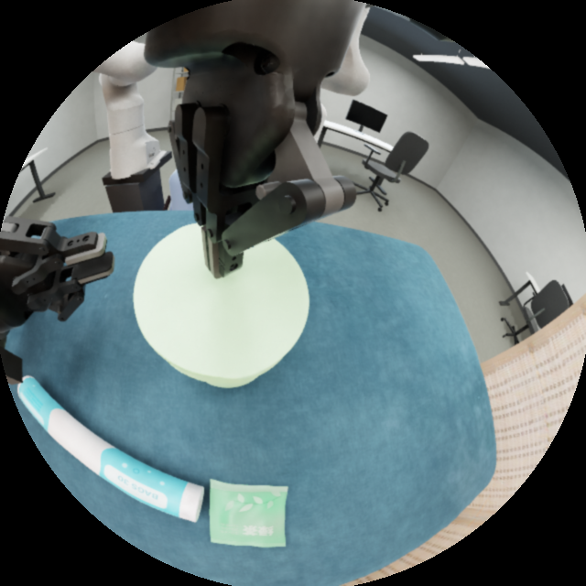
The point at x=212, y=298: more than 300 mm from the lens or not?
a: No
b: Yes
a
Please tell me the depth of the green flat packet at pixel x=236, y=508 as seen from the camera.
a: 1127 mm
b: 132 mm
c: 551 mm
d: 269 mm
b
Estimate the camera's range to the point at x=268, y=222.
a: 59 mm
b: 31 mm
a
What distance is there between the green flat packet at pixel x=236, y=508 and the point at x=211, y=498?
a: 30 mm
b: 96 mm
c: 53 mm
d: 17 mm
a
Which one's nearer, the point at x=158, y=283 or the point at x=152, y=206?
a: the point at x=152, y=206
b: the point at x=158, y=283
b
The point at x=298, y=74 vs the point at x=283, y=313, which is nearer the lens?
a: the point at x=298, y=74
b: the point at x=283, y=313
a
